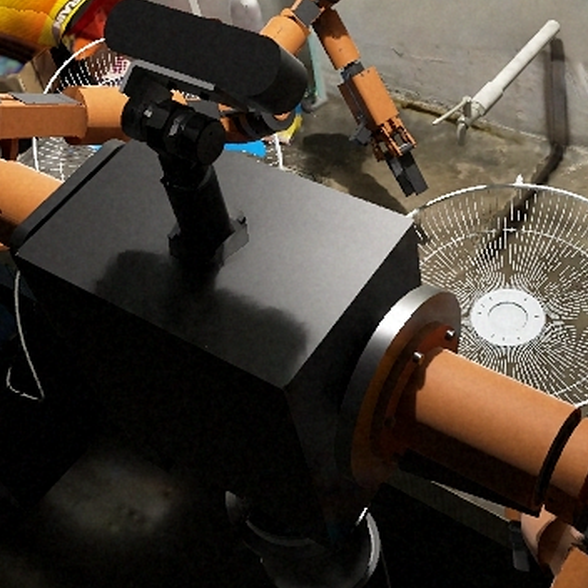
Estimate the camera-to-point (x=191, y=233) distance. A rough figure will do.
Looks like 29 in.
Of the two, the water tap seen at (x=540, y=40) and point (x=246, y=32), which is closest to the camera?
The closer one is point (x=246, y=32).
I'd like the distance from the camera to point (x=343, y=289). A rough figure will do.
Its depth is about 28 in.
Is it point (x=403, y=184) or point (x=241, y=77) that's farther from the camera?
Point (x=403, y=184) is more distant.
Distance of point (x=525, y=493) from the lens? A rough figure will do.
The camera is 27 in from point (x=525, y=493).
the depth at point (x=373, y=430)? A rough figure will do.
Its depth is about 29 in.
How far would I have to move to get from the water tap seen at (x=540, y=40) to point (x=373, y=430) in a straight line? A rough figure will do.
Best guess: 36 in.
